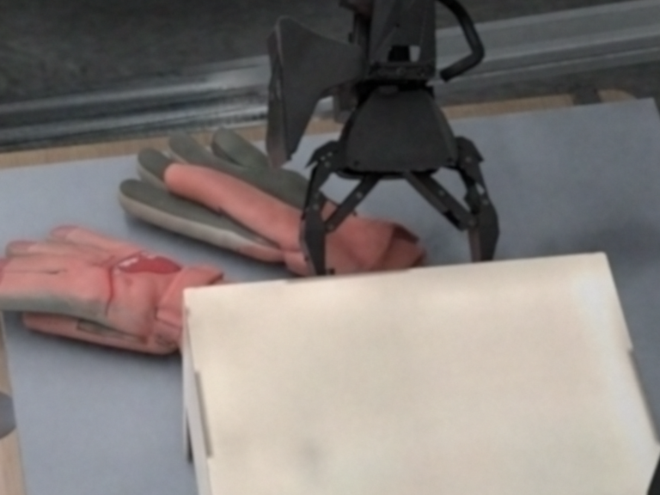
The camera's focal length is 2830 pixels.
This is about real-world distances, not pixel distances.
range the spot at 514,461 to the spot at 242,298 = 21 centimeters
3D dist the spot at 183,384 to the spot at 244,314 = 10 centimeters
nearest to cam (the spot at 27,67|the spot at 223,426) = The spot at 223,426
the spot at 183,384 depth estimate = 182 centimeters
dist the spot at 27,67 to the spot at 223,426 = 144 centimeters
